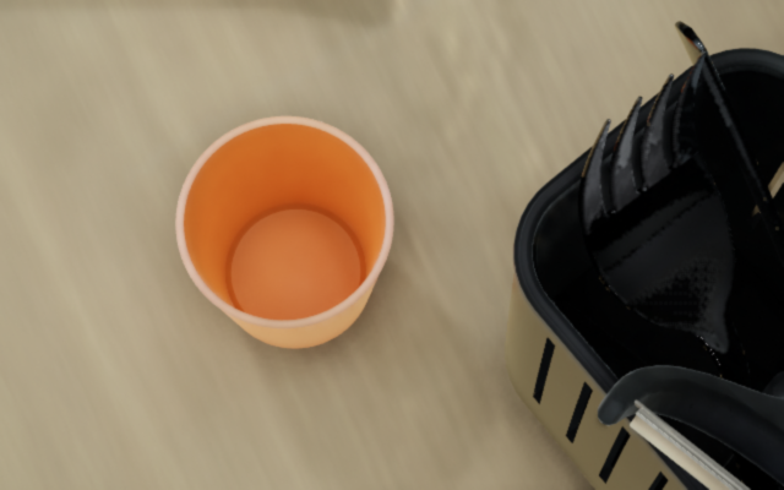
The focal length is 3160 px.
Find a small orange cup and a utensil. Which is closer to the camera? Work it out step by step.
Small orange cup: pixel (297, 263), depth ≈ 63.7 cm
Utensil: pixel (731, 128), depth ≈ 53.1 cm
Depths: 53.1 < 63.7
Closer to the camera: utensil
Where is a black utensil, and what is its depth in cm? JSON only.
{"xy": [716, 412], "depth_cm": 52.6}
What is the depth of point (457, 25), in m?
0.650
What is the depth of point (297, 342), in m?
0.619
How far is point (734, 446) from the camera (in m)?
0.529
